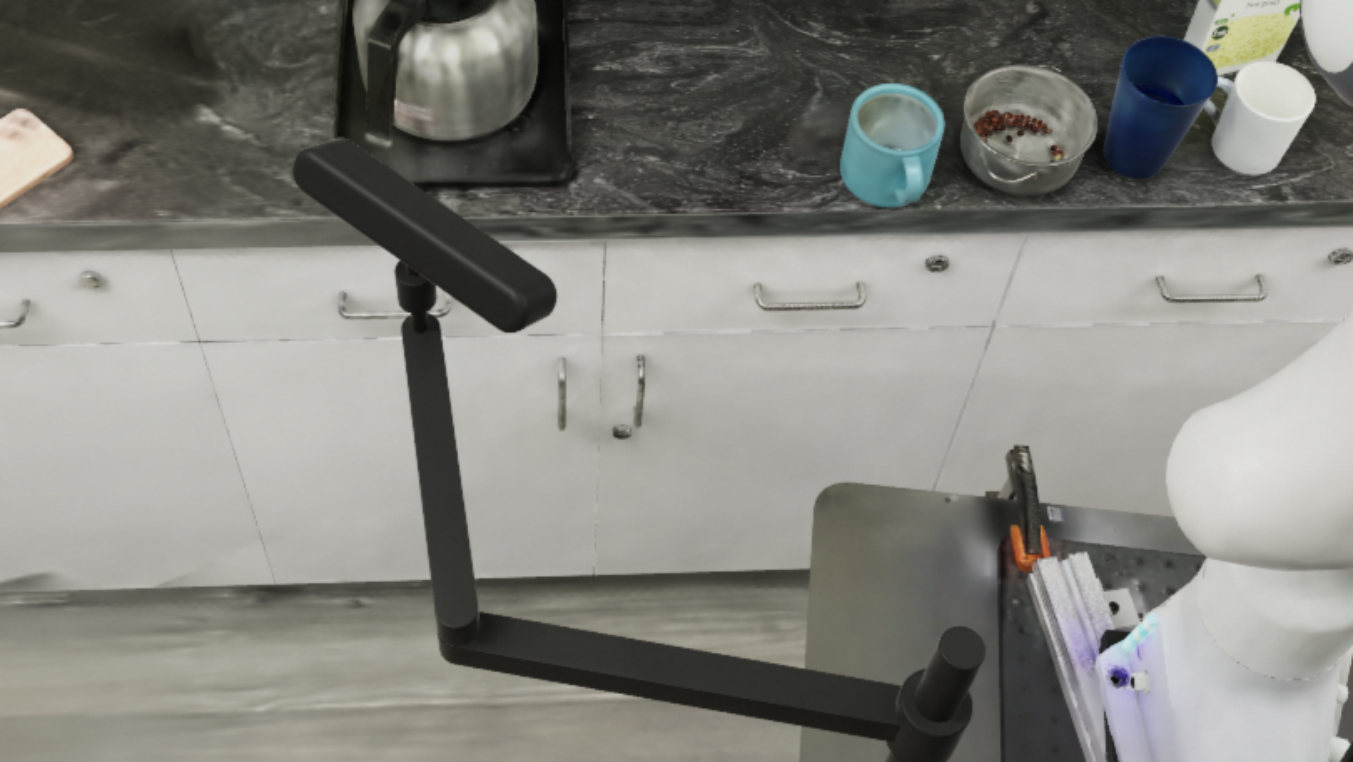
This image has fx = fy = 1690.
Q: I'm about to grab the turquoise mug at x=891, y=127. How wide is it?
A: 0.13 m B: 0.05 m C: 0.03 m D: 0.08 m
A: D
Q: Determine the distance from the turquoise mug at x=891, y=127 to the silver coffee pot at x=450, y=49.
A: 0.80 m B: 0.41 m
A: B
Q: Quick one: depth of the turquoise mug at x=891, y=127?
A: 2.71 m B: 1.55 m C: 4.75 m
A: B
